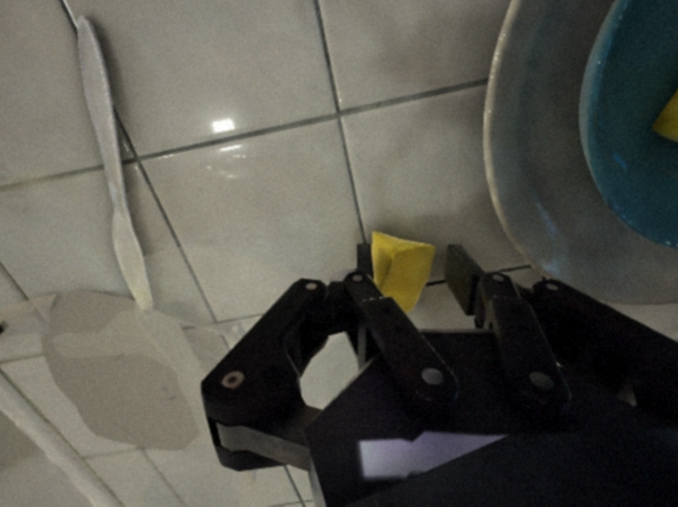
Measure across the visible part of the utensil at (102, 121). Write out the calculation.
Actual size ≈ 15.6 cm
Endpoints: (82, 15), (140, 311)
Size in the image = sqrt((140 - 82)^2 + (311 - 15)^2) = 302 px
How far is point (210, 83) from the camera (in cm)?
14.7
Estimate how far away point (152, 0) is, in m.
0.13
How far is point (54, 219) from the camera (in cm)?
17.3
